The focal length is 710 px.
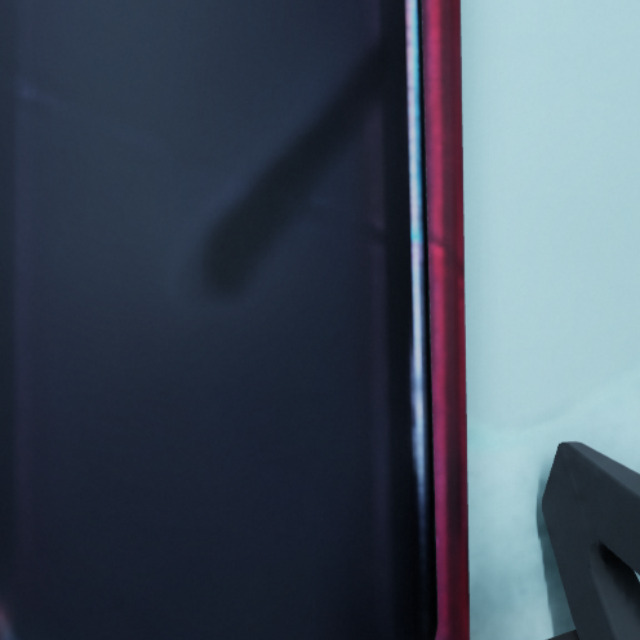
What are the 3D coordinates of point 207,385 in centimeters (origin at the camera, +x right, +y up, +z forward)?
(-1.9, -1.1, 11.6)

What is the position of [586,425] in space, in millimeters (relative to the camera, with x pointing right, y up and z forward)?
(45, -18, 129)

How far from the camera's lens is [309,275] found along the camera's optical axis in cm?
11.8

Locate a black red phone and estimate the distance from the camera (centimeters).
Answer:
[173,332], 11.6 centimeters

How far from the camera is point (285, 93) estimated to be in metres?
0.119

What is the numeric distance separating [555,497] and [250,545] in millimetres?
48

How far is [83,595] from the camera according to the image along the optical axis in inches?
4.45

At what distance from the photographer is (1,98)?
11.5 centimetres

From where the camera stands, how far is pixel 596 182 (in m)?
0.133

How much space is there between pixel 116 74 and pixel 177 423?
0.197 ft

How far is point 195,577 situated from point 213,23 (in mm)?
93

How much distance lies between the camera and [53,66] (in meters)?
0.116

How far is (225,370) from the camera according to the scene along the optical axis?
0.382 feet

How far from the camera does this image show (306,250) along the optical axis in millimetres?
119
